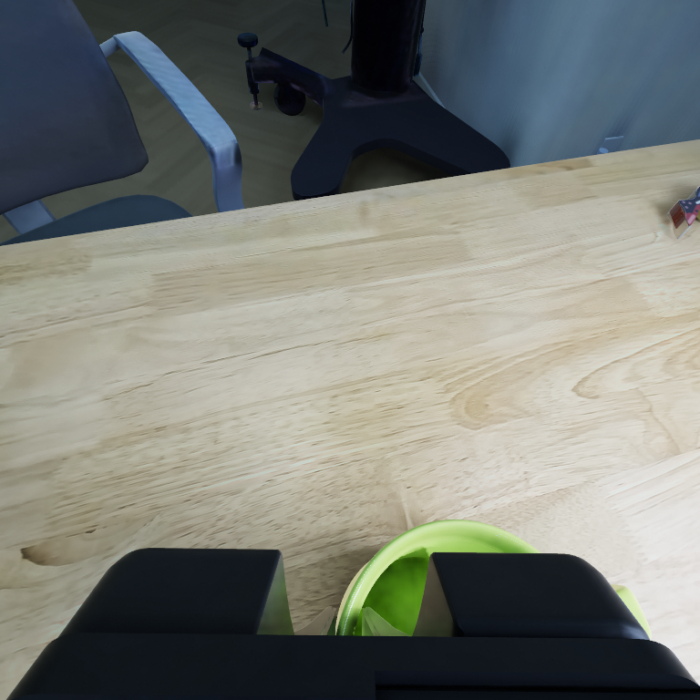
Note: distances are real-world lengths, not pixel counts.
The spot at pixel 91,99 and the spot at pixel 689,155 are 85.5cm apart.
The spot at pixel 553,448 has a depth from the camera of 26.5cm.
The spot at pixel 689,155 lies at roughly 45.4cm from the camera.
Relative to the camera, the spot at pixel 91,99 sits at a depth of 63.0cm.
Weighing the spot at pixel 117,404 against the spot at pixel 506,272 for camera distance, the nearer is the spot at pixel 117,404.
Of the spot at pixel 425,519 and the spot at pixel 633,298, the more remote from the camera is the spot at pixel 633,298.
The spot at pixel 553,448 lies at a distance from the spot at pixel 633,298 of about 17.0cm.
